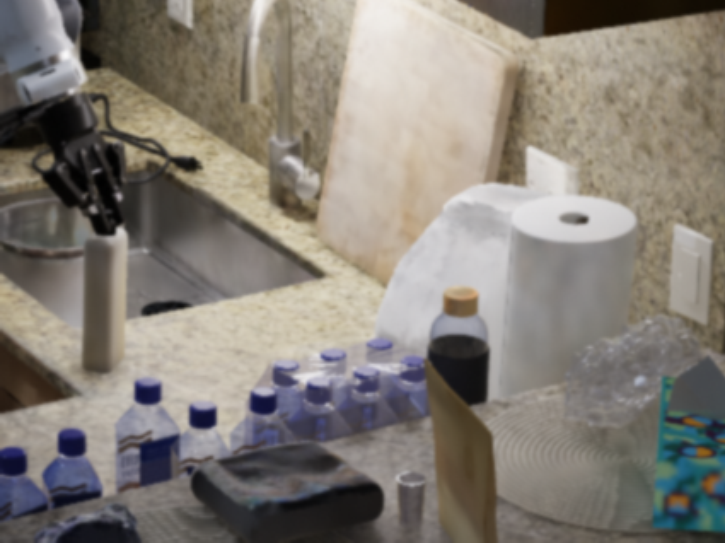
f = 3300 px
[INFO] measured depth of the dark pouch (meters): 3.52
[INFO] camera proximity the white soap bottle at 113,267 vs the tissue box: tissue box
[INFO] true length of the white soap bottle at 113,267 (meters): 0.18
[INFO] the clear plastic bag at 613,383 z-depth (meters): 3.77
